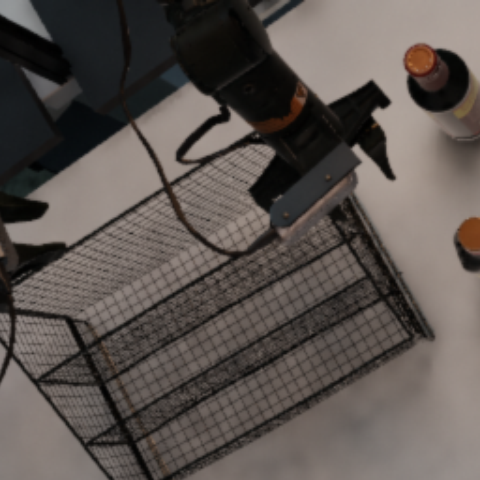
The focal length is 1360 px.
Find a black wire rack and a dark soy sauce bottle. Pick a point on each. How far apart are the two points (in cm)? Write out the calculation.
Black wire rack: at (405, 308), depth ≈ 144.8 cm
Dark soy sauce bottle: at (441, 81), depth ≈ 129.5 cm
Difference across the image ≈ 21.5 cm
Depth difference = 144.8 − 129.5 = 15.3 cm
Distance = √(difference across the image² + depth difference²) = √(21.5² + 15.3²) = 26.4 cm
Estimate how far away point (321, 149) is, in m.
1.097
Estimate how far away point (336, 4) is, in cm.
153.2
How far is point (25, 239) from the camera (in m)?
1.610
